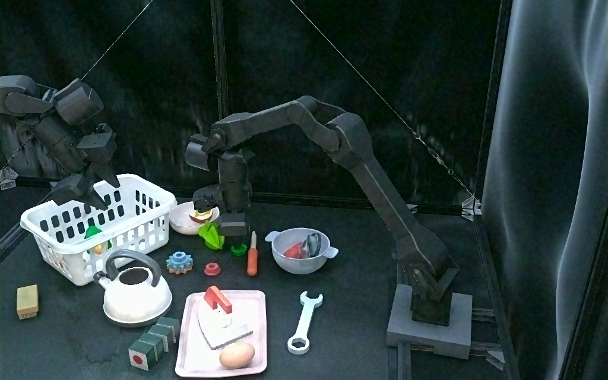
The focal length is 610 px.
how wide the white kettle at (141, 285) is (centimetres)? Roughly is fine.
11

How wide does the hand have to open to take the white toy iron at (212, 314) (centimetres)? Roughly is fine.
7

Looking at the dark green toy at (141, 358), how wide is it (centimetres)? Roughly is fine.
5

